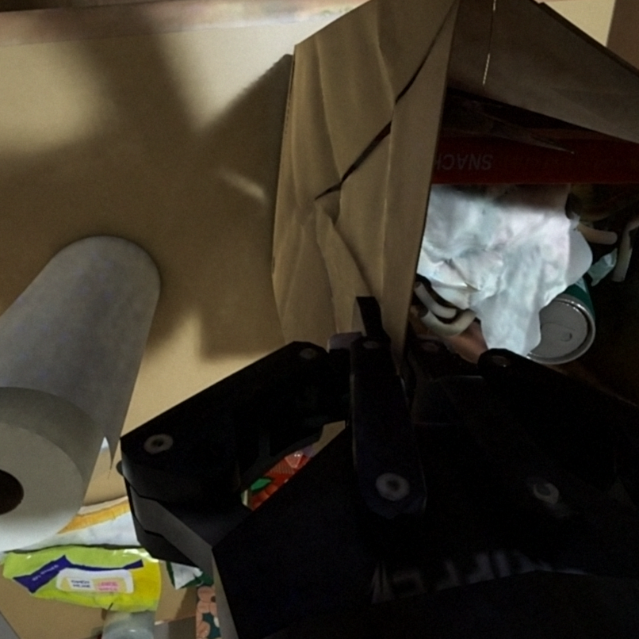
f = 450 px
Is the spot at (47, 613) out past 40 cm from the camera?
yes
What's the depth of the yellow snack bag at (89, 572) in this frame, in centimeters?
It's 62.5 cm away.
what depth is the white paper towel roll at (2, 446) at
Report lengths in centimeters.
The depth is 24.8 cm.
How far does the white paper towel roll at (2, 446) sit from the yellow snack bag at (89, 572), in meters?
Roughly 0.497 m in a straight line.
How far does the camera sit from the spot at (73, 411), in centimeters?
That's 28.4 cm.
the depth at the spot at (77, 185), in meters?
I'd estimate 0.450 m.
